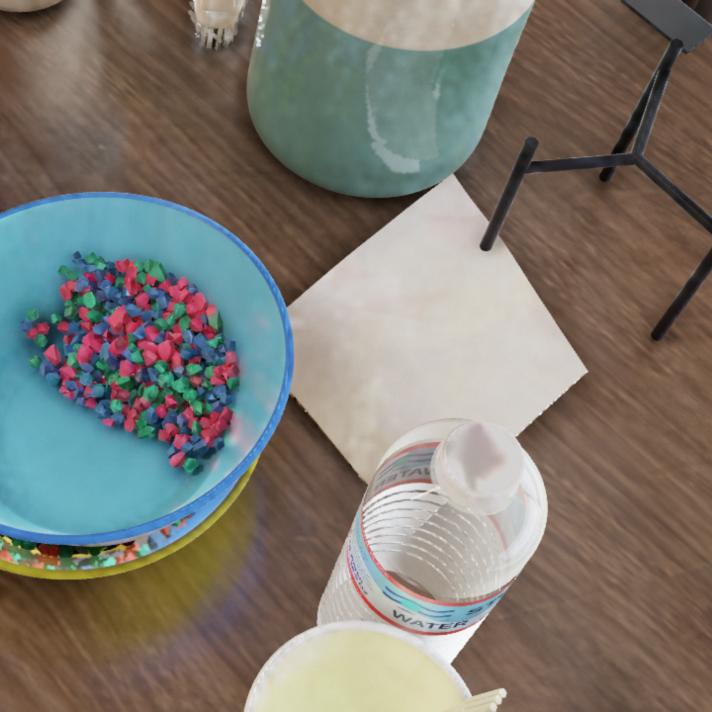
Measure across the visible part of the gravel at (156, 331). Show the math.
Physical span ~ 7.4 cm
Edge pixels: (102, 420), (187, 283)
Apparent span = sqrt((187 - 102)**2 + (420 - 283)**2) = 161 px
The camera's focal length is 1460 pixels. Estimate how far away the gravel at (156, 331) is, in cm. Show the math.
Distance from the camera = focal length * physical span / apparent span = 1460 * 7.4 / 161 = 67.1 cm
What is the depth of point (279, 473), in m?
0.701
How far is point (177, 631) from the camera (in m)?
0.663
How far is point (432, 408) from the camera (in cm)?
70.0
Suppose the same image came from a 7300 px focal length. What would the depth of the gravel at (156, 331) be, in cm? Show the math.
Distance from the camera = focal length * physical span / apparent span = 7300 * 7.4 / 161 = 335.5 cm
